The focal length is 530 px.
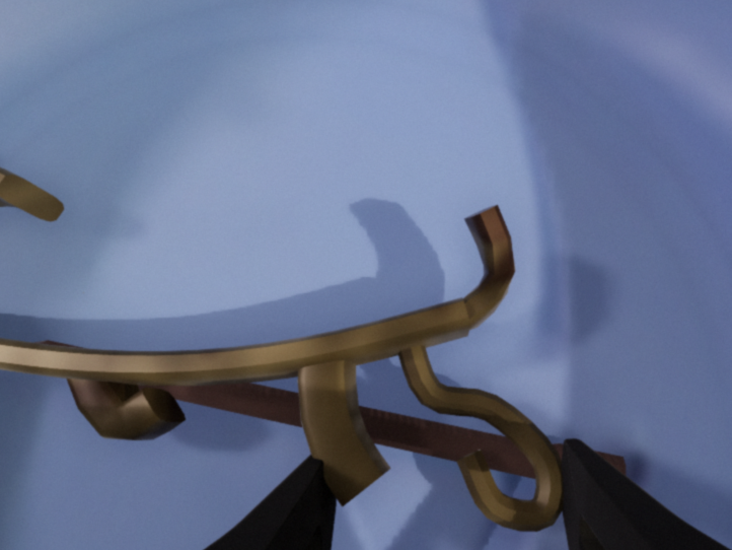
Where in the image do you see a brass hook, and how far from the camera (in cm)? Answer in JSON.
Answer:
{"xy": [350, 459], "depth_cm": 10.1}

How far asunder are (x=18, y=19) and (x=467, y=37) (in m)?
0.114

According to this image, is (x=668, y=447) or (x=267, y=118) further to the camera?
(x=267, y=118)

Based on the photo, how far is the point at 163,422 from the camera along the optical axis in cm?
11.3

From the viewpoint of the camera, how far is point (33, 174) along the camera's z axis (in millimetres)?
151

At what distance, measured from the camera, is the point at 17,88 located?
15.3 centimetres

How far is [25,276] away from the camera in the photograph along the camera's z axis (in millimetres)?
144

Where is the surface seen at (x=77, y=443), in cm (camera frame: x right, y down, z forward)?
(-6.7, 4.0, 13.2)

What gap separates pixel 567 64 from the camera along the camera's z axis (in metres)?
0.131

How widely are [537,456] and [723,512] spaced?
0.046m

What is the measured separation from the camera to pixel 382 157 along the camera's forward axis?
0.452ft

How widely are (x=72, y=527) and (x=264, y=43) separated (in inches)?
5.11

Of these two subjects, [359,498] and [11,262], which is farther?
[11,262]

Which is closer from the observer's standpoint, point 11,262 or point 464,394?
point 464,394

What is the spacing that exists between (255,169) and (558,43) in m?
0.083

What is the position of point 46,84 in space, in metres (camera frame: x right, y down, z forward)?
(-0.085, -0.051, 0.154)

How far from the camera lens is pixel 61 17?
0.148 meters

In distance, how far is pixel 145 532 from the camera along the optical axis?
0.409ft
